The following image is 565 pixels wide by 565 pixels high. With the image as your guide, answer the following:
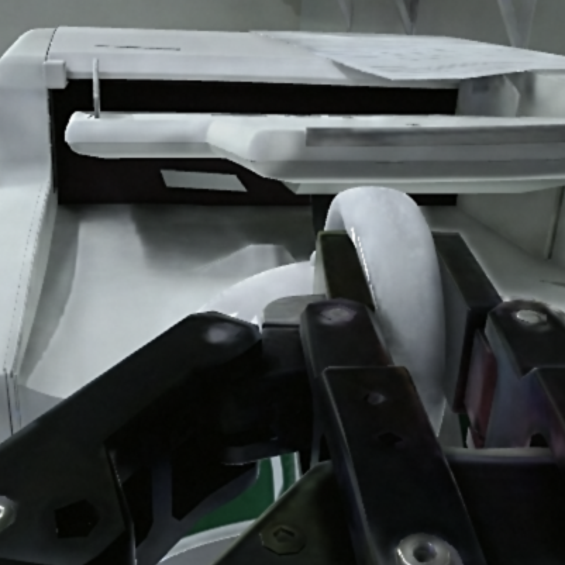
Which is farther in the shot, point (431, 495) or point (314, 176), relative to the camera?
point (314, 176)

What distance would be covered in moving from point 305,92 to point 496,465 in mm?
590

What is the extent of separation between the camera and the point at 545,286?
1.547 ft

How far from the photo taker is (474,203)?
690 mm

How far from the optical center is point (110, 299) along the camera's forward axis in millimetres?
457

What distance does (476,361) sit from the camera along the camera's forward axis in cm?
13.8

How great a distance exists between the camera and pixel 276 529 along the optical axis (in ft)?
0.288

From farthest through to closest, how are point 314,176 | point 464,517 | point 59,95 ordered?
point 59,95
point 314,176
point 464,517

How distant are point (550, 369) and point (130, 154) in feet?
1.376

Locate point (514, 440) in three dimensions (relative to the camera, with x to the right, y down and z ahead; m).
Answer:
(0.033, 0.022, 0.114)

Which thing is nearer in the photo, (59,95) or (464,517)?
(464,517)

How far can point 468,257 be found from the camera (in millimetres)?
158

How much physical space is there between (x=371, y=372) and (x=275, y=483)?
2.74 inches

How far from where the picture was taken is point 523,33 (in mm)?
1101

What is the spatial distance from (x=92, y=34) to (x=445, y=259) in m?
0.610

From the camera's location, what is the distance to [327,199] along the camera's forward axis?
0.699 metres

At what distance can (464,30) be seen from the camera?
1.283 meters

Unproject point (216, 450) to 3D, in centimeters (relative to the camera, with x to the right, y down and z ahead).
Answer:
(-1.0, 2.6, 12.6)

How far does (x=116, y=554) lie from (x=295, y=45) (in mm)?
654

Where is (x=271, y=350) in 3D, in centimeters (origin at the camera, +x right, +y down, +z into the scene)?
(-0.2, 1.1, 12.9)

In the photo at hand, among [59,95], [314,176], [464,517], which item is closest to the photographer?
[464,517]

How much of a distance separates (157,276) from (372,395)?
41.1cm
